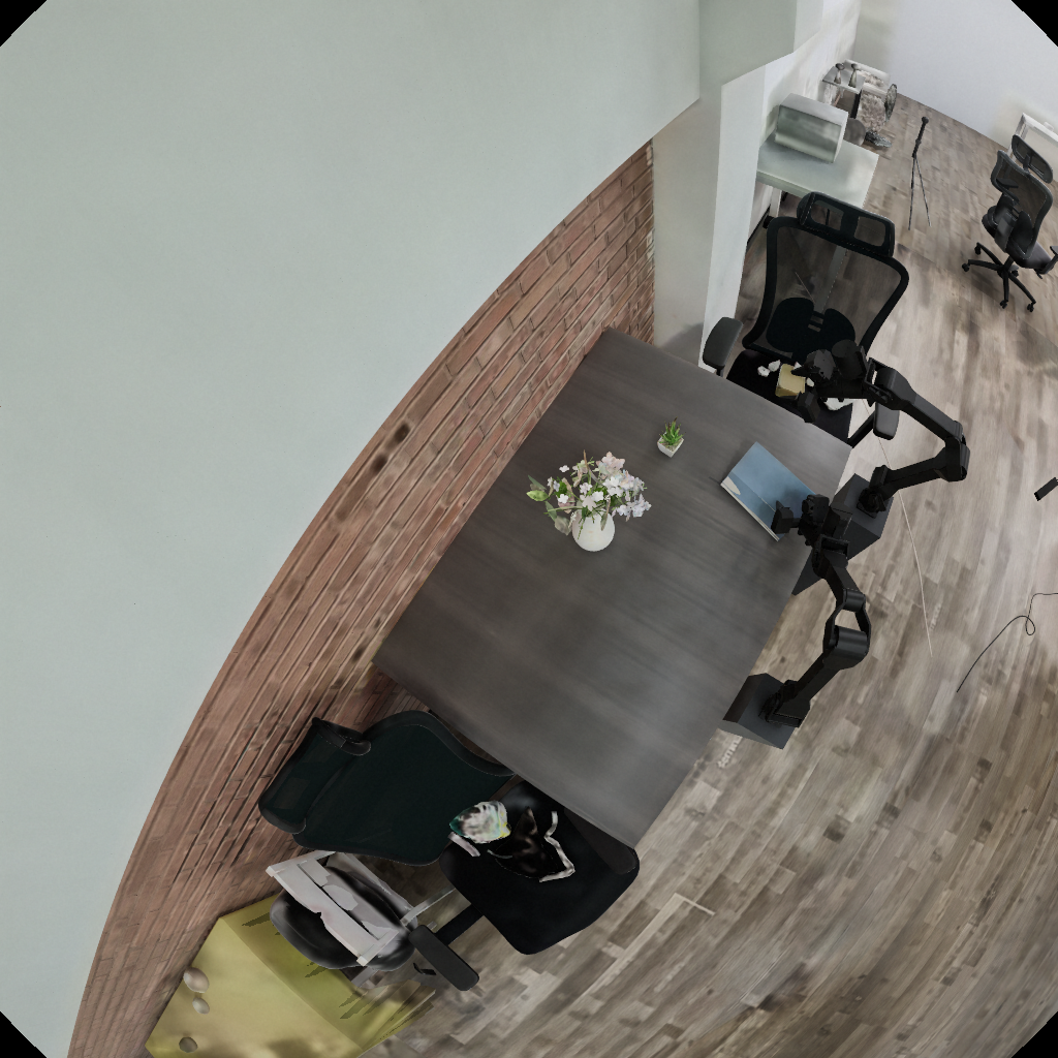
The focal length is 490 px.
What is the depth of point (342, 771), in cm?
101.6
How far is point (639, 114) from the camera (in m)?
0.712
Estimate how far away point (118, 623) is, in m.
0.396
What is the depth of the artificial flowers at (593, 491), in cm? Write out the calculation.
Actual span ≈ 20.3 cm
Endpoints: (543, 514), (631, 475)
Span in the image = √((631 − 543)² + (514 − 475)²) = 96 px
Distance = focal length × actual span ÷ span in the image = 490 × 20.3 ÷ 96 = 103.6 cm
